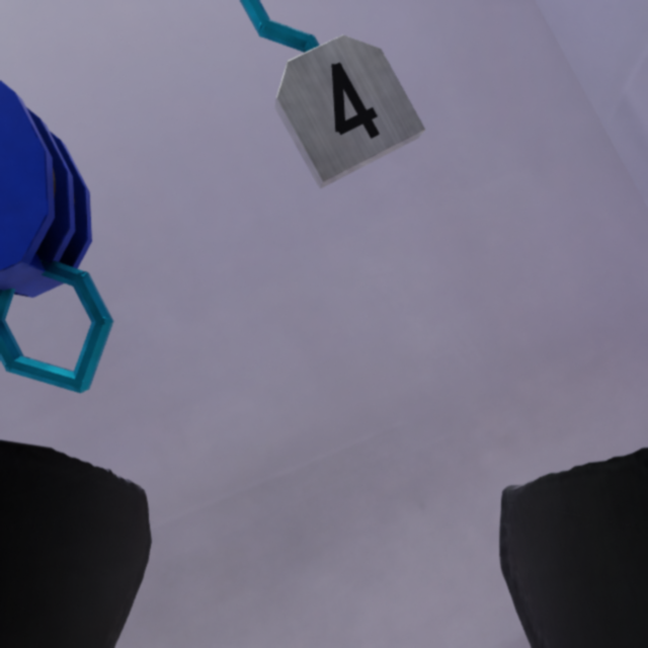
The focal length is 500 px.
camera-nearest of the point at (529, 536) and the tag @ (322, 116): The point at (529, 536)
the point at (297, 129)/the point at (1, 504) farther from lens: The point at (297, 129)
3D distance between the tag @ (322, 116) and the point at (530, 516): 11 cm
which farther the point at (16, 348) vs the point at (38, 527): The point at (16, 348)
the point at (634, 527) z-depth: 4 cm
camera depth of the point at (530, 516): 6 cm
